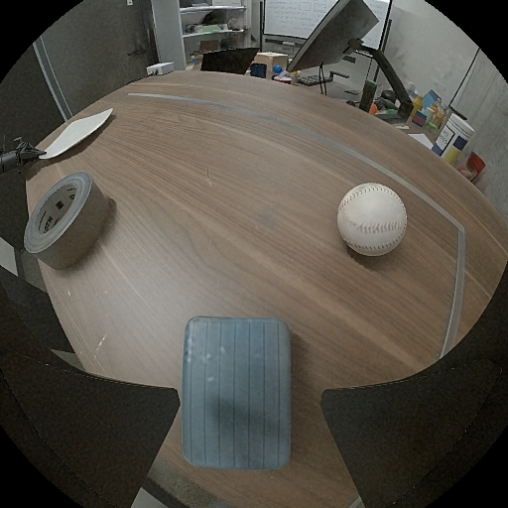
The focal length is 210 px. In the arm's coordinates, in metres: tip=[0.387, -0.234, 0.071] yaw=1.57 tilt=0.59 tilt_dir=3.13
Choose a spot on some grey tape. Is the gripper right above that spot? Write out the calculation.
Grey tape: pixel (63, 212)
Where the gripper would land: (250, 392)
Error right in the image ≈ -0.297 m
Error up in the image ≈ 0.189 m
Image right, in the arm's axes = (cos(yaw), sin(yaw)) = (cos(1.57), sin(1.57)) = (0.001, 1.000)
Image up, in the arm's axes = (-sin(yaw), cos(yaw)) = (-1.000, 0.001)
Move = error right × image right + error up × image up = -0.297 × (0.001, 1.000) + 0.189 × (-1.000, 0.001) = (-0.189, -0.297) m
Target = tip + move = (0.387, -0.234) + (-0.189, -0.297) = (0.198, -0.531) m
Distance to move = √((-0.189)² + (-0.297)²) = 0.352 m
Lined up (within 0.02 m)? 0.352 ≥ 0.02, so no
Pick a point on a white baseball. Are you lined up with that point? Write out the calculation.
White baseball: pixel (368, 211)
Where the gripper would land: (250, 392)
Error right in the image ≈ 0.101 m
Error up in the image ≈ 0.130 m
Image right, in the arm's axes = (cos(yaw), sin(yaw)) = (cos(1.57), sin(1.57)) = (0.001, 1.000)
Image up, in the arm's axes = (-sin(yaw), cos(yaw)) = (-1.000, 0.001)
Move = error right × image right + error up × image up = 0.101 × (0.001, 1.000) + 0.130 × (-1.000, 0.001) = (-0.130, 0.101) m
Target = tip + move = (0.387, -0.234) + (-0.130, 0.101) = (0.257, -0.133) m
Distance to move = √((-0.130)² + 0.101²) = 0.165 m
Lined up (within 0.02 m)? 0.165 ≥ 0.02, so no
